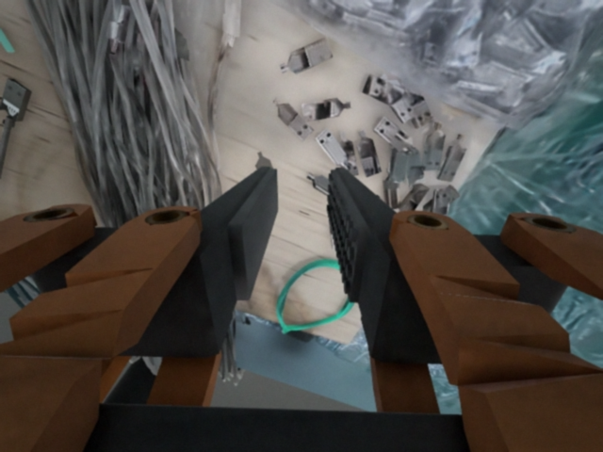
Could you figure out which of the plug shell at 411,95 and the green ring at 345,307 is farther away? Return JSON.
=> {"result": "green ring"}
whats closer to the camera the surface at 526,419 or the grey cable plug at 17,93
Return JSON.
=> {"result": "surface at 526,419"}
How far into the scene is the surface at 323,442, counting from the camera? Answer in cm. Return JSON.
=> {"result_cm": 1.5}
Depth estimate for the surface at 242,152, please. Answer in cm. Return JSON.
=> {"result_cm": 18.6}
